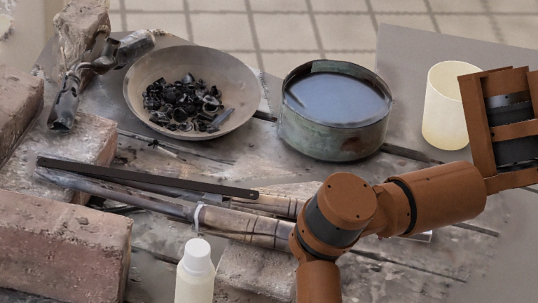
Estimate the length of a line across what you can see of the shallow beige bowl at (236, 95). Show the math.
Actual span ≈ 20.6 cm
Edges: (123, 92), (261, 92)
Apparent span = 261 − 123 = 138 px
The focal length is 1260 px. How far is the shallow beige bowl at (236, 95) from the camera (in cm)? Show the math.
Distance from the camera = focal length × actual span / apparent span = 1260 × 20.6 / 138 = 188.1 cm
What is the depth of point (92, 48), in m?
1.877
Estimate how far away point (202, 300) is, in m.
1.529
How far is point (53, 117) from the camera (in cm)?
171.4
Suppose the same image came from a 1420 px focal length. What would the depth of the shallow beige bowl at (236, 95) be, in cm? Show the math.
Distance from the camera = focal length × actual span / apparent span = 1420 × 20.6 / 138 = 212.0 cm
